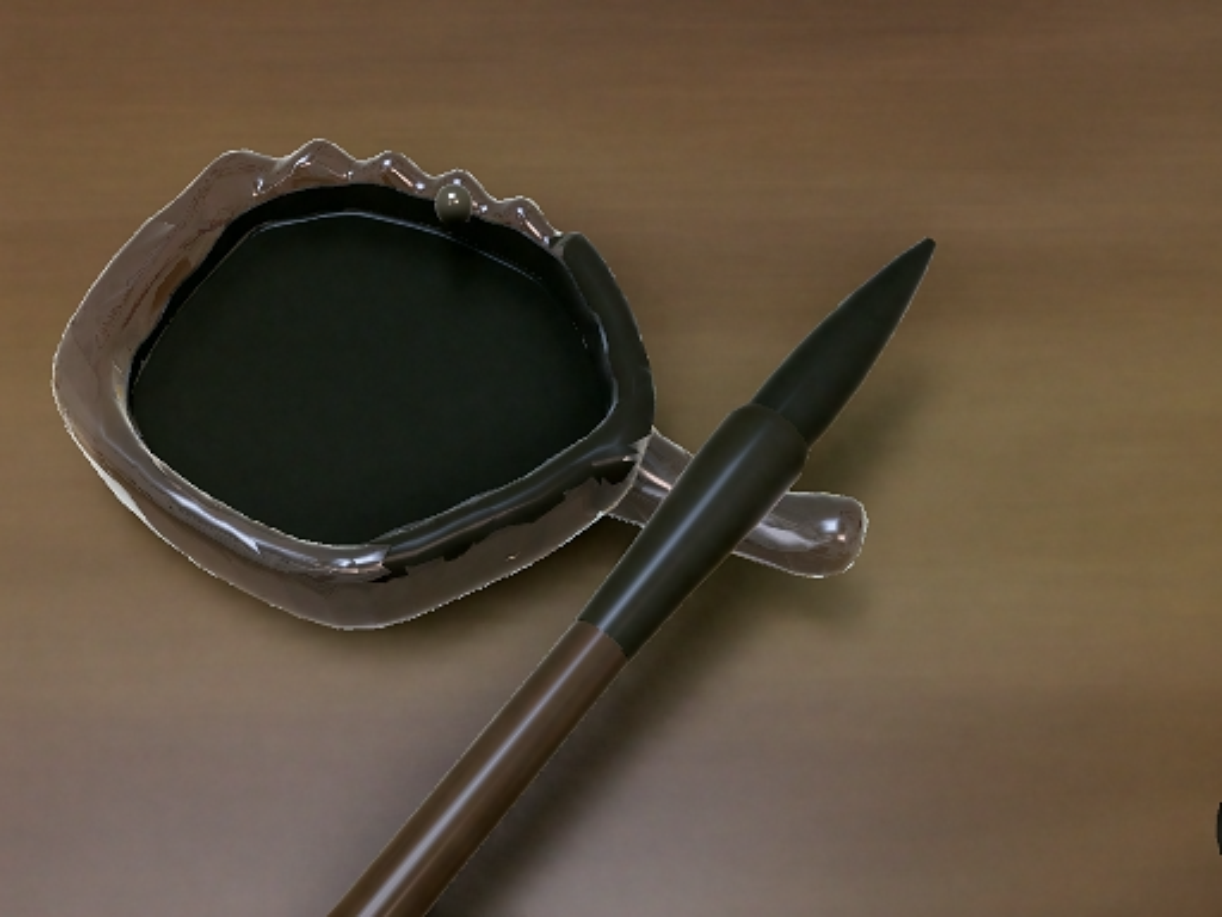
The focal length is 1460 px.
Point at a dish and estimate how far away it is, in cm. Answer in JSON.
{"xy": [289, 306], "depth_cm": 20.6}
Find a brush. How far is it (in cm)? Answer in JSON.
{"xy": [717, 502], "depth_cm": 17.1}
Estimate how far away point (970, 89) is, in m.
0.252
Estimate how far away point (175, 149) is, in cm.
23.9
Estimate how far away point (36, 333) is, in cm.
21.7
